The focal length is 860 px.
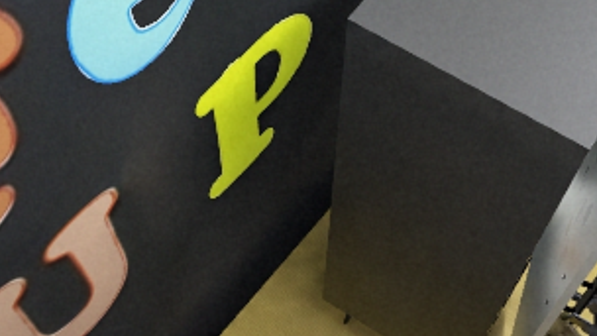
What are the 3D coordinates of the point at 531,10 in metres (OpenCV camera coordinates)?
(0.282, -0.191, 1.031)

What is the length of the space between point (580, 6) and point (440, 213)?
0.346 metres

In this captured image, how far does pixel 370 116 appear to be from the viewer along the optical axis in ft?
3.739

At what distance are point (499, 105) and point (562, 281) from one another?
41.6 cm

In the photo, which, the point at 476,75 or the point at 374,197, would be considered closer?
the point at 476,75

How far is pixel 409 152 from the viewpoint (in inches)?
45.09

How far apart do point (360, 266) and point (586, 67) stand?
63.3cm

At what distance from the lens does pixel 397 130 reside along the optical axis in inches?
44.28

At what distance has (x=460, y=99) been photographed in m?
0.999

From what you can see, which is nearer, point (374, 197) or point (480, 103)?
point (480, 103)

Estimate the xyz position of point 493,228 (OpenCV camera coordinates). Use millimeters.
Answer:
(268, 83, 1159)

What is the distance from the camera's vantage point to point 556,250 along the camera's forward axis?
142.5 cm

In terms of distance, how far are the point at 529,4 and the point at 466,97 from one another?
0.152m

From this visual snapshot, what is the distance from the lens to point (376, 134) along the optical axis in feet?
3.814

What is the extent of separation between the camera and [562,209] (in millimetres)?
1521

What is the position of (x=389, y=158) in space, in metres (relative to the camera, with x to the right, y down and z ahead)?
(0.126, -0.014, 1.185)

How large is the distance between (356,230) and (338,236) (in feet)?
0.206

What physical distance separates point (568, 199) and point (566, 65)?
0.554m

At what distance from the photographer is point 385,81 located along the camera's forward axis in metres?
1.062

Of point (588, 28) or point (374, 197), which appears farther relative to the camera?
point (374, 197)

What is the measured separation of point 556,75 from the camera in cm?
98.0
